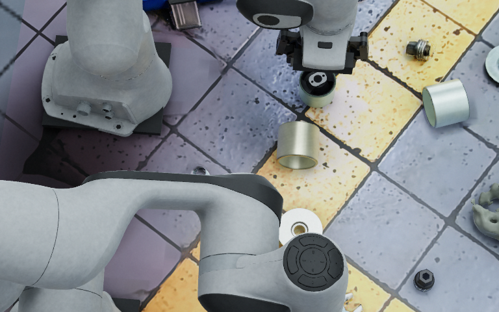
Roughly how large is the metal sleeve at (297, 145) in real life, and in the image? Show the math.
Physical span ≈ 6.9 cm
Edges: (277, 144), (318, 146)
Apparent span = sqrt((318 - 277)^2 + (146 - 144)^2) = 41 px
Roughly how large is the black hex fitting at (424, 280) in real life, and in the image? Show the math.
Physical span ≈ 3.3 cm
Edges: (415, 274), (432, 286)
Apparent span = sqrt((432 - 415)^2 + (286 - 274)^2) = 21 px
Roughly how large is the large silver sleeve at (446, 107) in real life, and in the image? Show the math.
Physical span ≈ 7.1 cm
Edges: (440, 82), (451, 124)
Apparent span = sqrt((451 - 440)^2 + (124 - 82)^2) = 43 px
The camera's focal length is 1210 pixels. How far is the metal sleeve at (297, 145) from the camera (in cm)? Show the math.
Depth = focal length * physical span / apparent span = 1210 * 6.9 / 41 = 203.6 cm
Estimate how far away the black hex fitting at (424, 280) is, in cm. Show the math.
Depth = focal length * physical span / apparent span = 1210 * 3.3 / 21 = 190.1 cm
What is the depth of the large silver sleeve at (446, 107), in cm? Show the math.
Depth = focal length * physical span / apparent span = 1210 * 7.1 / 43 = 199.8 cm
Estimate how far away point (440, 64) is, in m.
2.103
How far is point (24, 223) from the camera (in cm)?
127.0
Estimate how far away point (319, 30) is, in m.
1.784
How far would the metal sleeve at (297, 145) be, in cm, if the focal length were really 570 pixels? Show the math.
Depth = focal length * physical span / apparent span = 570 * 6.9 / 41 = 95.9 cm
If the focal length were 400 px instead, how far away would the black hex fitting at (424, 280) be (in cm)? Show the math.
Depth = focal length * physical span / apparent span = 400 * 3.3 / 21 = 62.9 cm
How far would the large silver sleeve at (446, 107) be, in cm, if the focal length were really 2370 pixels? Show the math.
Depth = focal length * physical span / apparent span = 2370 * 7.1 / 43 = 391.3 cm
